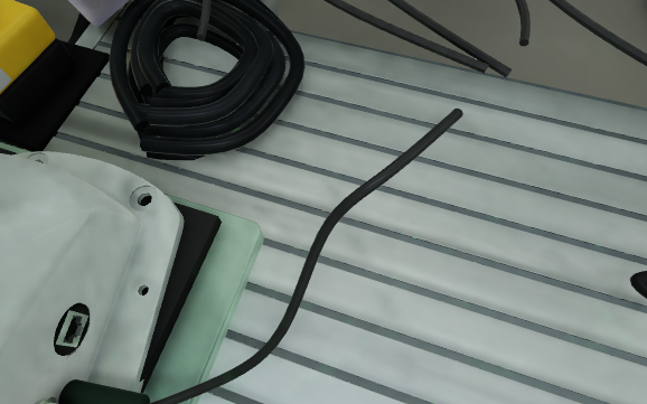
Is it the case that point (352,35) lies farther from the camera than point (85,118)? yes
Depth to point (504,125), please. about 29.4 centimeters
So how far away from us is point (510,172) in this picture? about 27.8 centimeters
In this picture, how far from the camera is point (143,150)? about 27.7 centimeters
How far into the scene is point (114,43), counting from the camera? about 29.8 centimeters
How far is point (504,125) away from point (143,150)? about 26.1 centimeters
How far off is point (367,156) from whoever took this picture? about 28.5 centimeters
